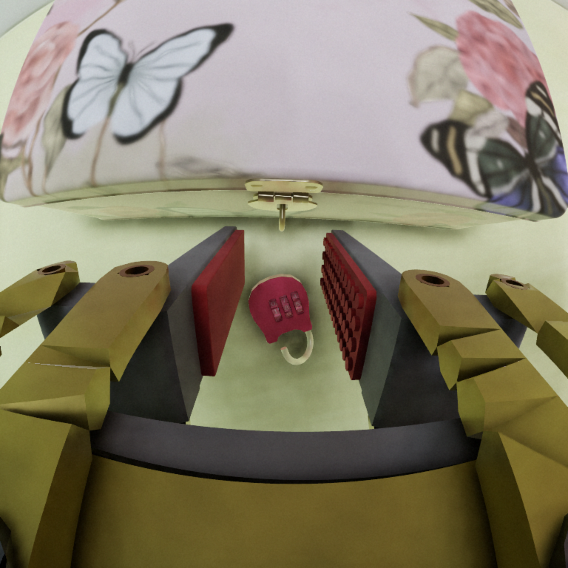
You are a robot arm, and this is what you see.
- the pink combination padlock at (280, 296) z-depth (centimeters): 14.8
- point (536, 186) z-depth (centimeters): 7.7
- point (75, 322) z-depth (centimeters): 2.7
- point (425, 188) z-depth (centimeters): 7.7
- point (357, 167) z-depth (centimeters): 7.5
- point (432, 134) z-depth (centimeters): 7.5
